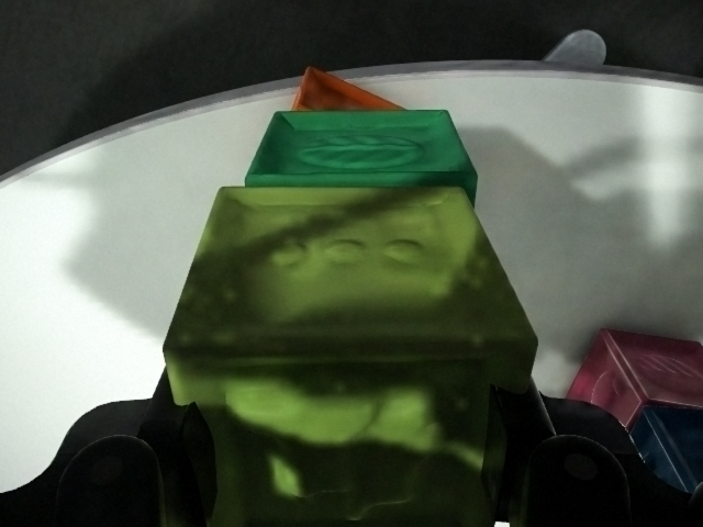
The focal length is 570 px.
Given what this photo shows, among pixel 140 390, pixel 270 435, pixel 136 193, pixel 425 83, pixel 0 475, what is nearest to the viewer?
pixel 270 435

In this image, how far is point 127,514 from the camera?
67 millimetres

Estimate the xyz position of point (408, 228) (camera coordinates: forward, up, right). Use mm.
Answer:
(112, 7, 11)

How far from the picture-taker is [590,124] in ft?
0.763

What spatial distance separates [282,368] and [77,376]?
26.8cm

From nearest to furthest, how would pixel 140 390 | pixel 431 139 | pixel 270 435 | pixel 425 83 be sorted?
pixel 270 435, pixel 431 139, pixel 425 83, pixel 140 390

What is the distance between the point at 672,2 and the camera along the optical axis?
87.6 cm

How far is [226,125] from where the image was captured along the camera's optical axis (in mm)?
235

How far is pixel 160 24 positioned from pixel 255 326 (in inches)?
38.01

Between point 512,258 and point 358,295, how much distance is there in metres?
0.189

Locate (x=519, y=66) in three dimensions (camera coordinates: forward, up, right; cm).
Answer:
(22.6, 7.8, 6.7)

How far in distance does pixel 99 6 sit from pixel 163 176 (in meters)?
0.819

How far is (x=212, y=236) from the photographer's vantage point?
0.105m

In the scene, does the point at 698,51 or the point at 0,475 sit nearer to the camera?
the point at 0,475

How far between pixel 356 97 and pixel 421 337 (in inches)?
6.30

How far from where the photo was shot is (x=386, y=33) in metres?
0.913

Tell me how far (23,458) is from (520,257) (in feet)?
1.036

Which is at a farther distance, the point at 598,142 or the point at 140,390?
the point at 140,390

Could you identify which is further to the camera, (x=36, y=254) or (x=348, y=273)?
(x=36, y=254)

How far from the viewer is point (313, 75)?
8.45 inches

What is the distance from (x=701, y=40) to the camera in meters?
0.903

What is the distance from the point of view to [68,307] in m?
0.287

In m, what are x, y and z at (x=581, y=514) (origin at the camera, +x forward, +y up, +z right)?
(0.067, -0.029, 0.027)
